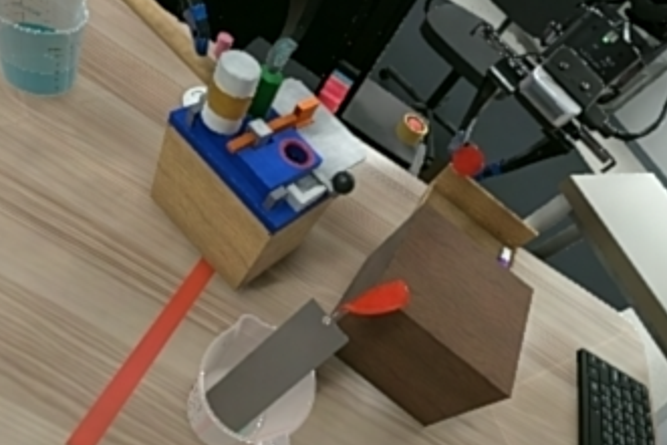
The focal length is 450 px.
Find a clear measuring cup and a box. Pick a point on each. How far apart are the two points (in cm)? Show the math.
Clear measuring cup: at (43, 61), depth ≈ 44.7 cm
Box: at (240, 218), depth ≈ 39.9 cm
Offset across the image ≈ 26.1 cm
Depth offset = 44.7 - 39.9 = 4.8 cm
Straight-line distance = sqrt(offset across the image^2 + depth offset^2) = sqrt(26.1^2 + 4.8^2) = 26.5 cm
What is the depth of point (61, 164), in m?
0.459
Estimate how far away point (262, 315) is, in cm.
46.9
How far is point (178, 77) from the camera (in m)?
0.598
